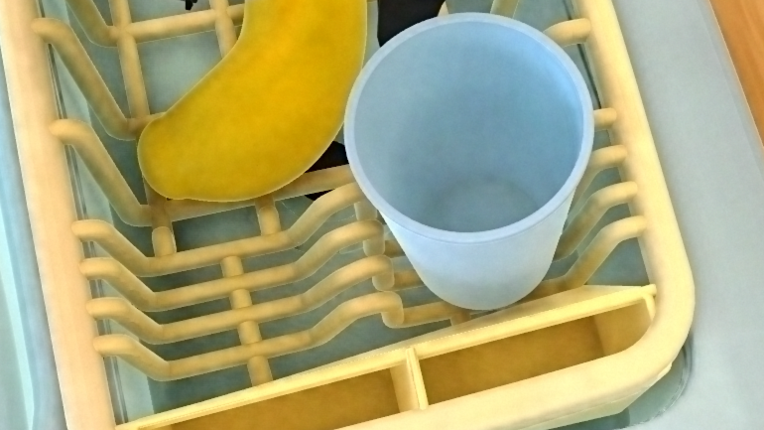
**Question:** To pick up the light blue cup at column 460, row 147, how wide is it across?
A. 76 mm
B. 47 mm
C. 28 mm
**Answer:** B

